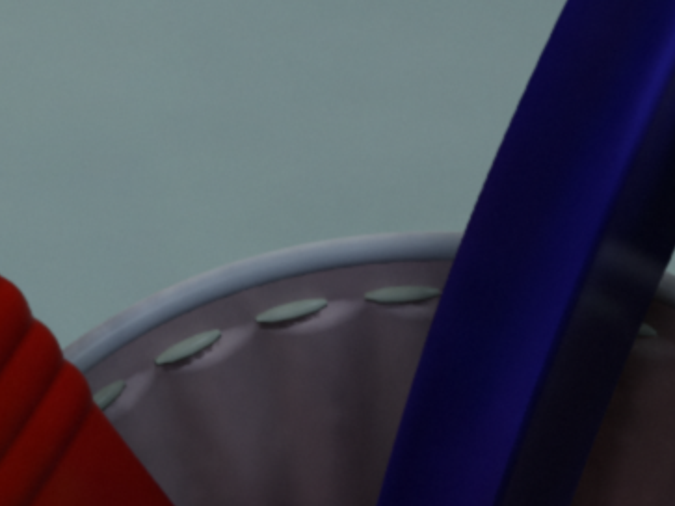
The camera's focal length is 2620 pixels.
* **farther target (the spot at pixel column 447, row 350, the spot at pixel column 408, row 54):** spot at pixel column 408, row 54
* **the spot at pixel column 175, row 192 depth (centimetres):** 44.0
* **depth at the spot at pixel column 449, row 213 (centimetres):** 43.2
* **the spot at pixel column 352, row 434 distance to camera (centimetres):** 29.0
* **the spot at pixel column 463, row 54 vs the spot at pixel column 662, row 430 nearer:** spot at pixel column 662, row 430
